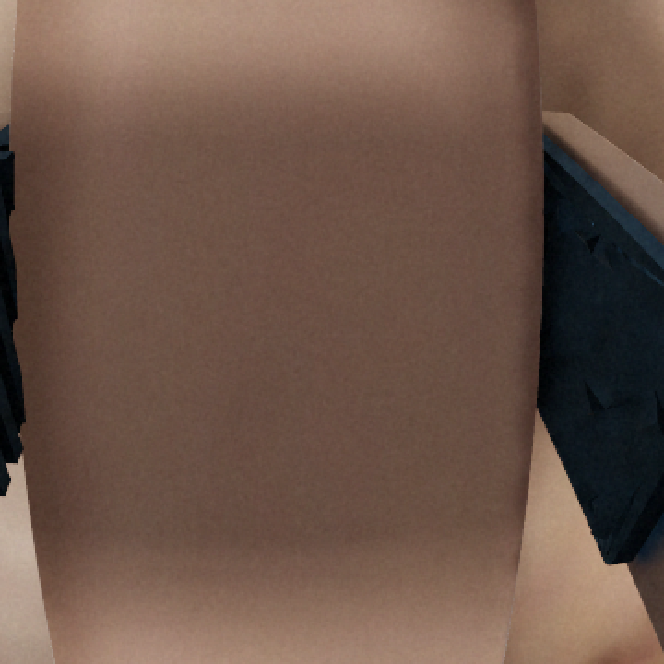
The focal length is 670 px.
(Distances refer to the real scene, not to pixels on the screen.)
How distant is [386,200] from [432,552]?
3.4 centimetres

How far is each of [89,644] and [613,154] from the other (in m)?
0.07

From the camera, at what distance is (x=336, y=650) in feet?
0.21

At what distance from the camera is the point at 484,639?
0.214 feet

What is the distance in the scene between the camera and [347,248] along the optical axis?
5.7 centimetres

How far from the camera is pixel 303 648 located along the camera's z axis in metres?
0.06

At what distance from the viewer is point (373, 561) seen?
6.2 cm

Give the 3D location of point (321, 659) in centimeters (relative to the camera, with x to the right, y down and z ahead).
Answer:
(-0.1, 3.4, 6.4)

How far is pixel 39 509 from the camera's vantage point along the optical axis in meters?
0.06

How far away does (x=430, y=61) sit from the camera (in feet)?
0.18

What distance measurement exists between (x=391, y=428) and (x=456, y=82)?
3.1cm

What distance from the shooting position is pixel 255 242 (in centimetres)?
5.6

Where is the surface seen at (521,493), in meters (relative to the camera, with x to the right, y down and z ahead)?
(0.018, 0.016, 0.062)

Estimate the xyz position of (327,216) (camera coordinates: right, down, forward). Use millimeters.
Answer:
(0, -10, 56)

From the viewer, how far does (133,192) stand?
5.4 cm

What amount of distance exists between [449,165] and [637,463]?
0.096 feet

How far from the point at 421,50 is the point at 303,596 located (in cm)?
5.2

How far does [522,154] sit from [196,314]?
0.105 feet
